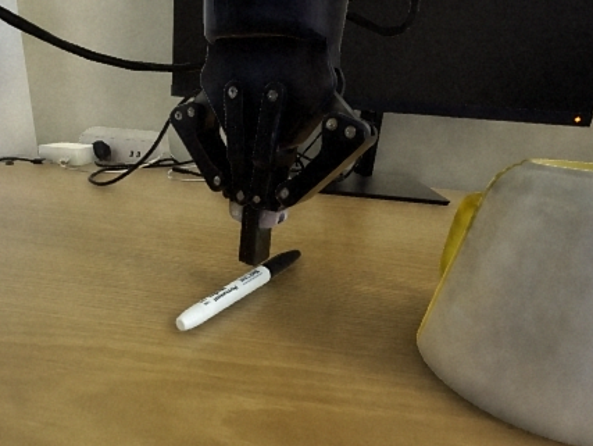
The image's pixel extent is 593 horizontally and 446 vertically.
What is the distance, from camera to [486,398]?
0.543 ft

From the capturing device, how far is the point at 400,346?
0.683 feet

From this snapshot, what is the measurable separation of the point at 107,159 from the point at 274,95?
626mm

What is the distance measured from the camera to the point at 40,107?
0.814 metres

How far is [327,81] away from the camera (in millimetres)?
193

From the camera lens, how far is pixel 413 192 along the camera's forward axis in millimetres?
644

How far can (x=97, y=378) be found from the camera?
0.149 m

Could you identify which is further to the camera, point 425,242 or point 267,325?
point 425,242

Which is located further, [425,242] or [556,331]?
[425,242]

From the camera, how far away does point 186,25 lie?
1.919ft

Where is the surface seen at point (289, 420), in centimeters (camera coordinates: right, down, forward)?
(-0.3, 8.0, 14.4)

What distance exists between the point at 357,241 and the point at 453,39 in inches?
14.45

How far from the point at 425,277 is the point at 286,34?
0.215 metres

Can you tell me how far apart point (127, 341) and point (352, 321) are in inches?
5.15

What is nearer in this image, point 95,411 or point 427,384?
point 95,411

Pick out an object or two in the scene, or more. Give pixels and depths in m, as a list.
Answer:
- white power adapter (46, 152): 0.634 m

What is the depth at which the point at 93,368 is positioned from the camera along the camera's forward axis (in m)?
0.154

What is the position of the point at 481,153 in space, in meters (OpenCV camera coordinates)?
(0.361, -0.133, 0.815)
